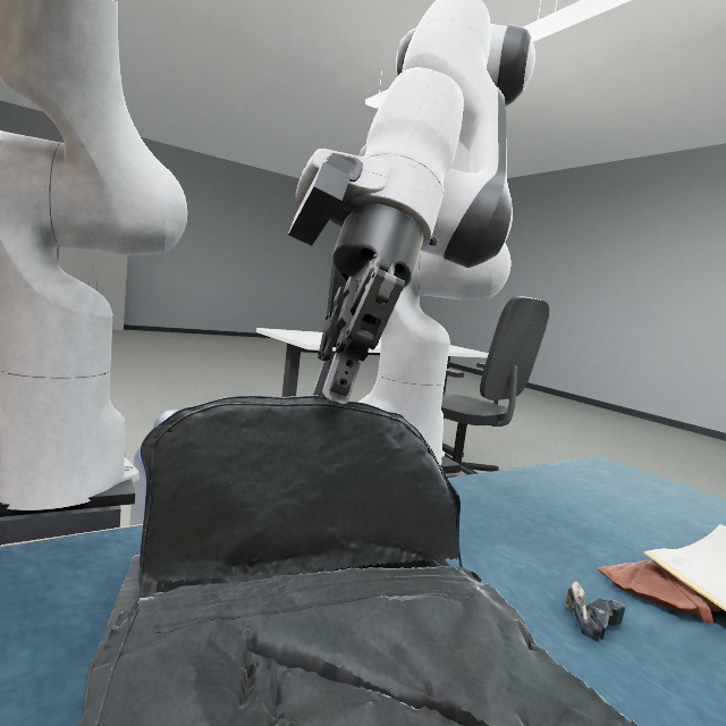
From where this photo was taken, how far away is the point at (424, 134)?

449mm

Depth of the point at (449, 701) from the viewer?

278mm

I need to know which is nearer the camera, the point at (55, 203) or the point at (402, 408).

the point at (55, 203)

Could you estimate how far the point at (11, 509) is from the camera?

521mm

